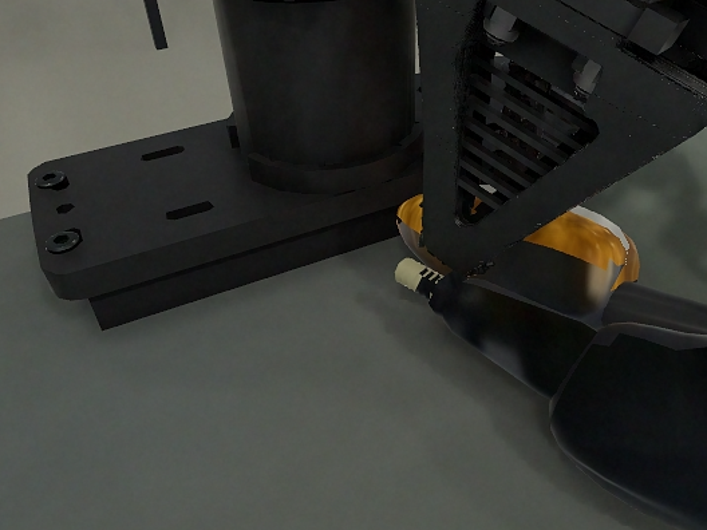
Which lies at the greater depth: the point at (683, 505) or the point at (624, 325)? the point at (624, 325)
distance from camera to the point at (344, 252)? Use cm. approximately 23.0 cm
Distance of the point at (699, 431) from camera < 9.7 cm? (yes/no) no
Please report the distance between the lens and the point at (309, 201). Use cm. approximately 20.9 cm
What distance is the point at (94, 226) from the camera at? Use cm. approximately 20.4 cm
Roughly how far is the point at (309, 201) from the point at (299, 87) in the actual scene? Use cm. approximately 3.5 cm
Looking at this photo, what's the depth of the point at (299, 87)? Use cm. approximately 19.3 cm
